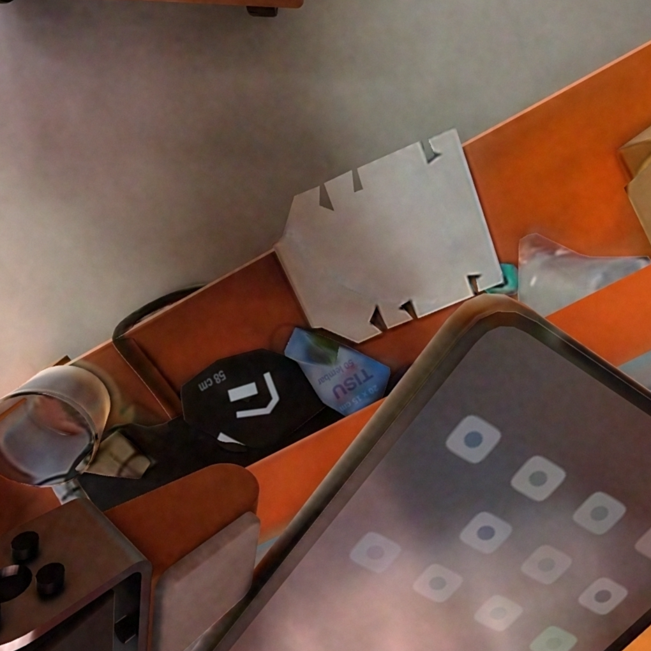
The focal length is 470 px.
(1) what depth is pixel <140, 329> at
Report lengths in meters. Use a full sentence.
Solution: The distance between the lens and pixel <140, 329> is 0.864 meters.
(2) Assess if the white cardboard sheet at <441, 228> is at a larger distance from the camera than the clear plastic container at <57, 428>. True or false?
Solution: false
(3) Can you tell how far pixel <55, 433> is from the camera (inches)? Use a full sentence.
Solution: Relative to the camera, pixel <55, 433> sits at a depth of 36.3 inches.
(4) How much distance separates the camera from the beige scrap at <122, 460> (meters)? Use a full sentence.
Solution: From the viewpoint of this photo, the beige scrap at <122, 460> is 0.828 meters away.
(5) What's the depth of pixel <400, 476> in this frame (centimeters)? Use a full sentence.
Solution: Along the camera's viewing axis, pixel <400, 476> is 9.7 centimeters out.
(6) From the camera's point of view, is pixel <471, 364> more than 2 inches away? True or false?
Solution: true
